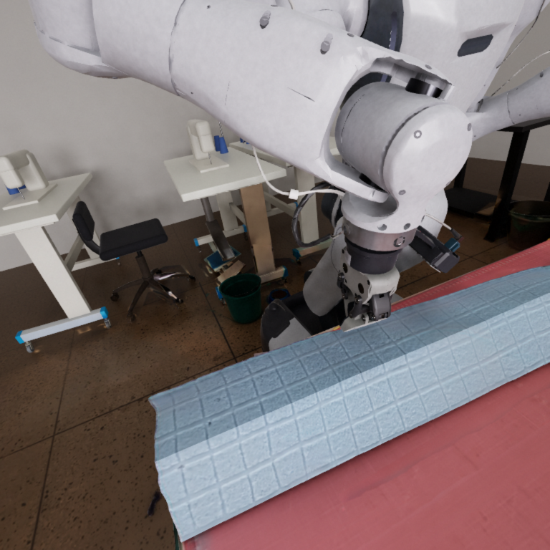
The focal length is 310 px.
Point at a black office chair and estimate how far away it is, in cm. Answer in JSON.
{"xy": [132, 243], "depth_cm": 183.2}
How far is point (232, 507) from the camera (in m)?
0.329
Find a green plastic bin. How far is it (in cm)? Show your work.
Position in the image: (232, 291)
Edge pixels: (240, 274), (240, 322)
Size in pixels = 322 − 274 = 48 px
Real size ≈ 29.1 cm
Distance from the camera = focal length × real size ÷ size in pixels = 310 × 29.1 ÷ 48 = 187.9 cm
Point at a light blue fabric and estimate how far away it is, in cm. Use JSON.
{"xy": [327, 409], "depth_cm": 35.9}
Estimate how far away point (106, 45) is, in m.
0.257
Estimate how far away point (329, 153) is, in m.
0.303
